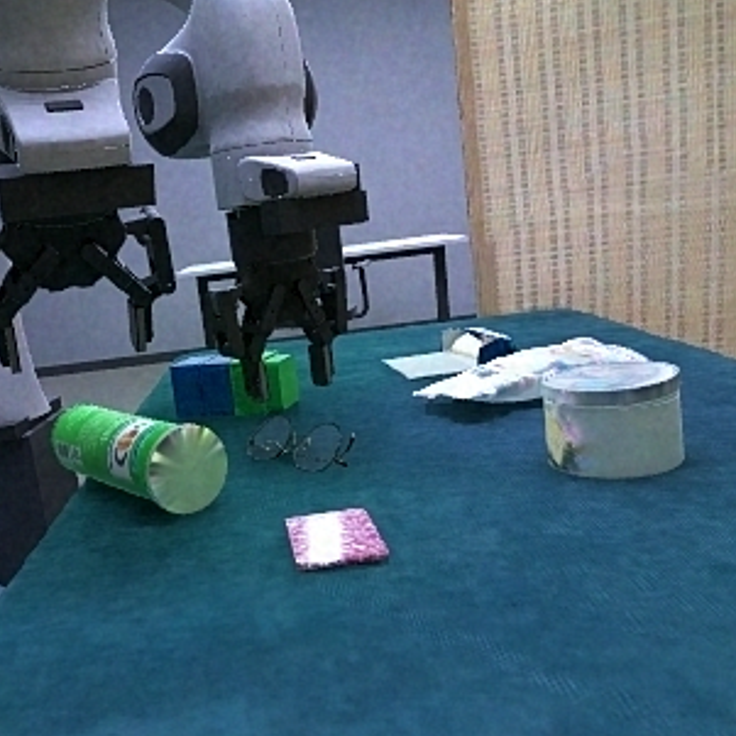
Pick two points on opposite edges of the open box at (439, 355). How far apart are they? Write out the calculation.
Actual size ≈ 14.6 cm
Endpoints: (393, 371), (502, 335)
Size in pixels = √((502 - 393)² + (371 - 335)²) = 115 px
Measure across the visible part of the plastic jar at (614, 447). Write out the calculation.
Actual size ≈ 5.5 cm
Endpoints: (611, 406), (617, 479)
Size in pixels = √((617 - 611)² + (479 - 406)²) = 73 px
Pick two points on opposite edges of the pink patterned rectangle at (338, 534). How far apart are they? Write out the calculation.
Actual size ≈ 5.7 cm
Endpoints: (291, 541), (373, 529)
Size in pixels = √((373 - 291)² + (541 - 529)²) = 83 px
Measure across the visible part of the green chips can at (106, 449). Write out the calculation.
Actual size ≈ 6.5 cm
Endpoints: (97, 481), (118, 413)
Size in pixels = √((118 - 97)² + (481 - 413)²) = 71 px
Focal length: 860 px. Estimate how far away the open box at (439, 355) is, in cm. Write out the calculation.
Distance from the camera = focal length · actual size / size in pixels = 860 · 14.6 / 115 = 109.2 cm
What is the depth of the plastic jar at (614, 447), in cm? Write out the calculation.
Distance from the camera = focal length · actual size / size in pixels = 860 · 5.5 / 73 = 64.8 cm
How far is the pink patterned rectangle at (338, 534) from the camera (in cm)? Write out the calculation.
Distance from the camera = focal length · actual size / size in pixels = 860 · 5.7 / 83 = 59.1 cm
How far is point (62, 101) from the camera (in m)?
0.487
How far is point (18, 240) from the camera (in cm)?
56.5
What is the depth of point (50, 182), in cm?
48.7
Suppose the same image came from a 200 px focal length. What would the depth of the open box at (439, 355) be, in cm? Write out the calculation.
Distance from the camera = focal length · actual size / size in pixels = 200 · 14.6 / 115 = 25.4 cm
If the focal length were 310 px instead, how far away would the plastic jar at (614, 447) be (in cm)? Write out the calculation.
Distance from the camera = focal length · actual size / size in pixels = 310 · 5.5 / 73 = 23.4 cm
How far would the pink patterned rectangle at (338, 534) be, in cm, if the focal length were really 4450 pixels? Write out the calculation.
Distance from the camera = focal length · actual size / size in pixels = 4450 · 5.7 / 83 = 305.6 cm
